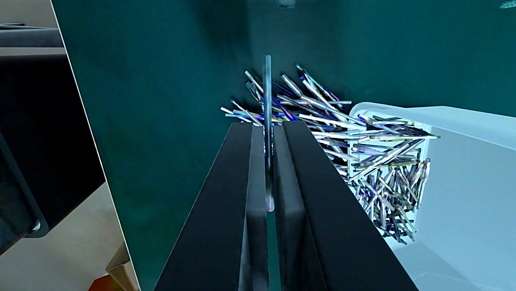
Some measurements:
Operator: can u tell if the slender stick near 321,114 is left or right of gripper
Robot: right
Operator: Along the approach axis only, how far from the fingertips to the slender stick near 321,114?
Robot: 8.5 cm
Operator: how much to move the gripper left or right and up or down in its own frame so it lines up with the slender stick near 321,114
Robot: right 4.1 cm; down 1.1 cm
